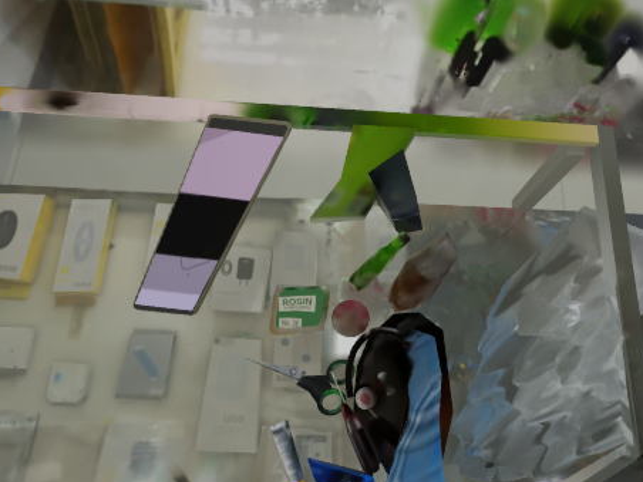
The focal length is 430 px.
The camera sees the long flat slab located at (242, 142) at a depth of 62.4 centimeters.
Relative to the camera, the blue striped pouch located at (406, 346) sits at a depth of 48.7 centimeters.
The camera sees the green box located at (337, 208) at a depth of 57.2 centimeters.
The camera is separated from the tall dark box located at (384, 186) by 49.0 centimeters.
The distance from the camera to pixel (434, 435) is 46.1 centimeters.
